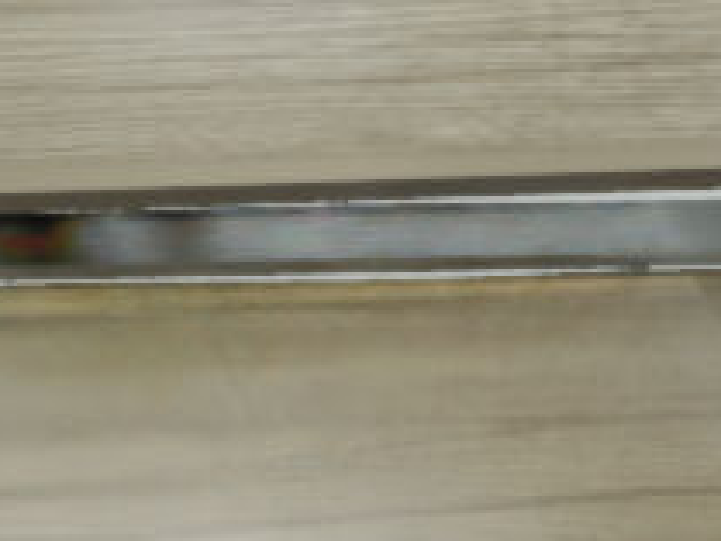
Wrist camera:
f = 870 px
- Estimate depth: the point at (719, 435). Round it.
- About 40 cm
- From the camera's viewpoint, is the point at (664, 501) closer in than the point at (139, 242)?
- Yes
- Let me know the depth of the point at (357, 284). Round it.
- About 44 cm
